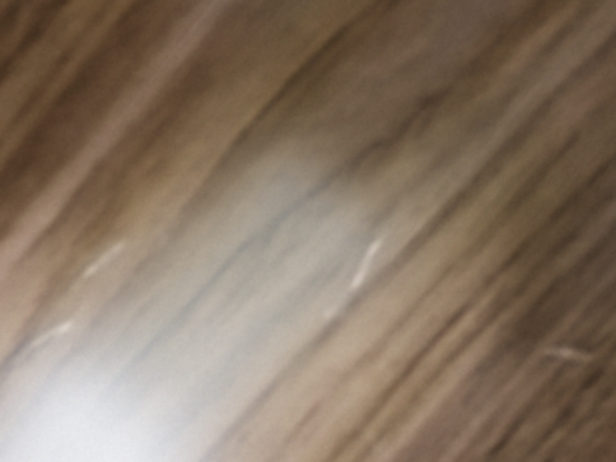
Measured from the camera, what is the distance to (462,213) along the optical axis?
22.6 centimetres

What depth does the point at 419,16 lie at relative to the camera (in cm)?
22.3

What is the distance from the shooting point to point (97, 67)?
0.710 feet

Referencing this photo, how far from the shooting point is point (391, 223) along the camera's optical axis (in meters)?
0.23

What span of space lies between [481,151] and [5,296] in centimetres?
8.0

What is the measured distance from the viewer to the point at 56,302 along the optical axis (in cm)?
21.9

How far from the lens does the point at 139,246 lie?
220 mm

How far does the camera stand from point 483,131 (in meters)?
0.23

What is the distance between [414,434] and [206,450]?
1.36 inches

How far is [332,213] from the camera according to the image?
224 mm

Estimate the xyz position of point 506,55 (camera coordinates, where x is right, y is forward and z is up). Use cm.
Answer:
(3.1, 22.5, 2.7)

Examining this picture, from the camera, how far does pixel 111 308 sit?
0.722 ft

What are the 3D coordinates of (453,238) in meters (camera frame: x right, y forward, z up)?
(0.023, 0.227, -0.001)

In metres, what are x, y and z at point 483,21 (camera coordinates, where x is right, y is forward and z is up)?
(0.027, 0.224, 0.033)
